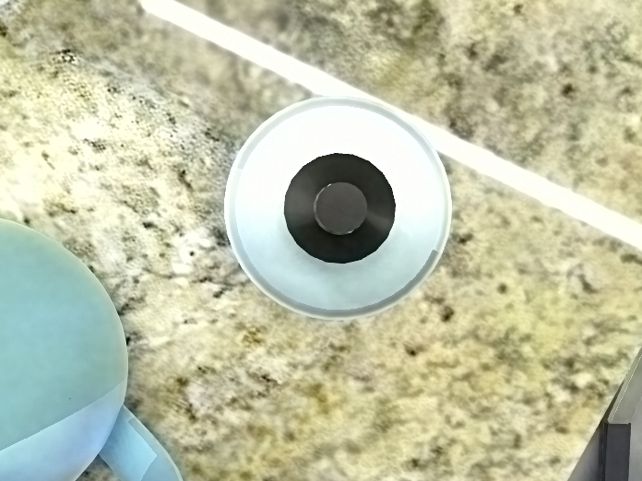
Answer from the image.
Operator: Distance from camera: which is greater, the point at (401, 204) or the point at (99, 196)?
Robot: point at (99, 196)
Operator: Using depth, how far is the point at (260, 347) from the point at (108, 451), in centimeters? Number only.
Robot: 8.1
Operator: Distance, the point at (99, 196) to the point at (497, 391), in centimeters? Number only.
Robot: 20.8
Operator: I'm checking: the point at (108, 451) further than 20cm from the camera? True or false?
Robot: true
